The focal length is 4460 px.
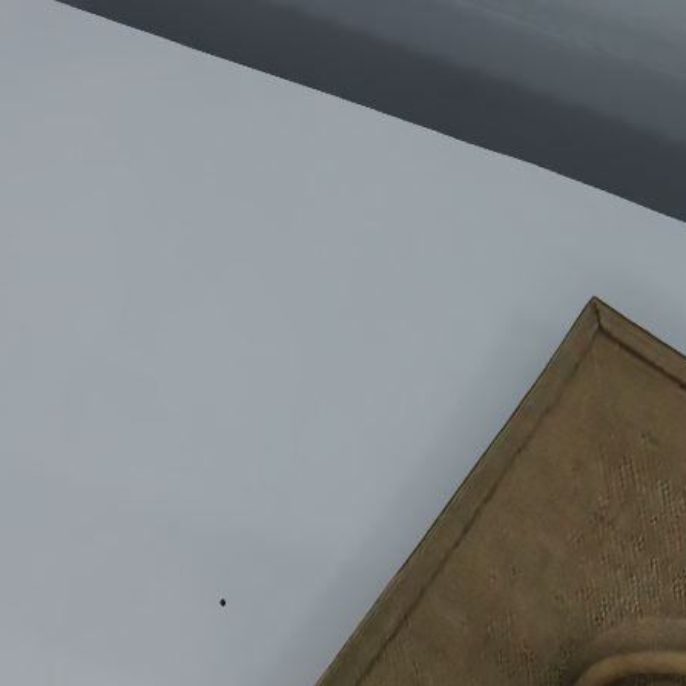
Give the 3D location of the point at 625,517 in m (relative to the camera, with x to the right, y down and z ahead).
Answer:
(0.154, 0.095, 2.423)

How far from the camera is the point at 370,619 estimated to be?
7.884ft

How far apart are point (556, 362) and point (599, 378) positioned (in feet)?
0.084

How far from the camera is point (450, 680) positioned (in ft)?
7.846

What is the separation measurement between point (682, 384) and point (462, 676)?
20.6 cm

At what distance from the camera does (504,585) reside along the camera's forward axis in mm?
2413

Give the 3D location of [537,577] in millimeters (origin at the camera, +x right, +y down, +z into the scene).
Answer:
(106, 127, 2414)

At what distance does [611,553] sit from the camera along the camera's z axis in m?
2.417

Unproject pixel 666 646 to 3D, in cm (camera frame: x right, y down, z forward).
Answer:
(17.4, 16.4, 239.6)

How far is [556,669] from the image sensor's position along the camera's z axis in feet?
7.856

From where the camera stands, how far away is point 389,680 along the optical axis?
2390mm

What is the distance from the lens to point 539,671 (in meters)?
2.395

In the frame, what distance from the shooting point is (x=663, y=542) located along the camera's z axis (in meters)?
2.418

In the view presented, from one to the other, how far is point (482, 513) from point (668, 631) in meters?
0.121

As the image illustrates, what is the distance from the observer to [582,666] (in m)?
2.395
